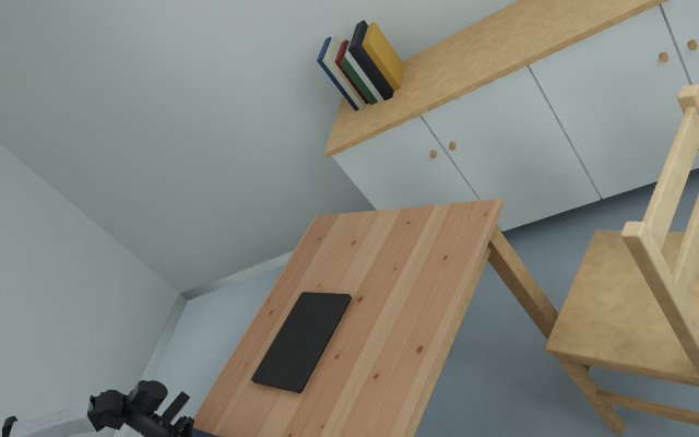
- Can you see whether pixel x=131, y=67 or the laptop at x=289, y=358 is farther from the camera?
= pixel x=131, y=67
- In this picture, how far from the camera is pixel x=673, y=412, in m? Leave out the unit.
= 1.52
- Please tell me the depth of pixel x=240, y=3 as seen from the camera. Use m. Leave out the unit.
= 2.49
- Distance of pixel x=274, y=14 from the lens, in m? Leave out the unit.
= 2.49
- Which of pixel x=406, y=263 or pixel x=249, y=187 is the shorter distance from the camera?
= pixel x=406, y=263
